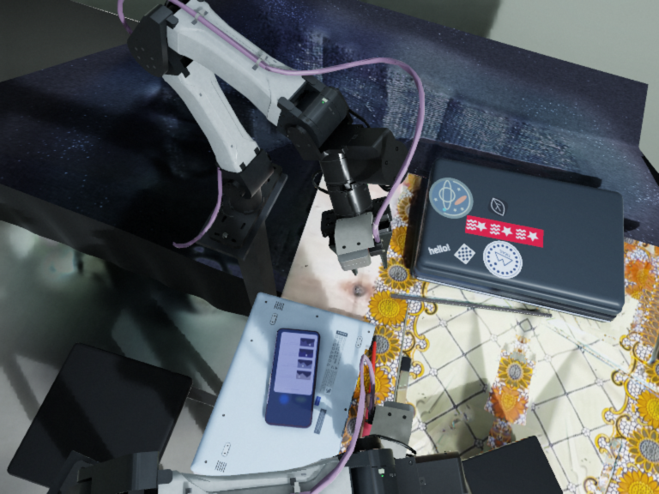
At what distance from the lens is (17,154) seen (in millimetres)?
1710

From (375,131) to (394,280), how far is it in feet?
1.378

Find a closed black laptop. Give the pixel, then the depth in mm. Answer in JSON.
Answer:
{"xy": [556, 249], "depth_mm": 987}

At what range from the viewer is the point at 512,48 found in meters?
1.135

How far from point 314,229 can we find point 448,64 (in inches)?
17.51

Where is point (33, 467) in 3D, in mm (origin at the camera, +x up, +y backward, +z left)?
(-495, -1188, 664)

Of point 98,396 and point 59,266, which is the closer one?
point 98,396

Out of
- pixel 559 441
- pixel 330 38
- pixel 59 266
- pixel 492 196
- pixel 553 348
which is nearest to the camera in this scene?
pixel 559 441

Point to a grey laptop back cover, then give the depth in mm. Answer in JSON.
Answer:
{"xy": [281, 448], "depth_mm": 856}

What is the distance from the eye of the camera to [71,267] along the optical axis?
1994mm

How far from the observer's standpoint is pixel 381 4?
2.015 metres

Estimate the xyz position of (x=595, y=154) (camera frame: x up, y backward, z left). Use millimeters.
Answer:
(185, -1062, -531)

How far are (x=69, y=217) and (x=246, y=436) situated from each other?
1197mm

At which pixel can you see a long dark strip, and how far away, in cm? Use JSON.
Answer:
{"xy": [404, 297], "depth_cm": 99.6}

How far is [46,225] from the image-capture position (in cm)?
190.7

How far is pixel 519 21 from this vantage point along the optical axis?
1.861 meters

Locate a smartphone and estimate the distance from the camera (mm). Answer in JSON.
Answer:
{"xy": [280, 412], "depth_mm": 872}

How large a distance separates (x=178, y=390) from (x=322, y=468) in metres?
0.854

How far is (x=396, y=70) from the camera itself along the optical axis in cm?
109.2

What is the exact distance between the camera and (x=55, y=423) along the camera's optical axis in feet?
4.044

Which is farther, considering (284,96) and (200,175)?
(200,175)
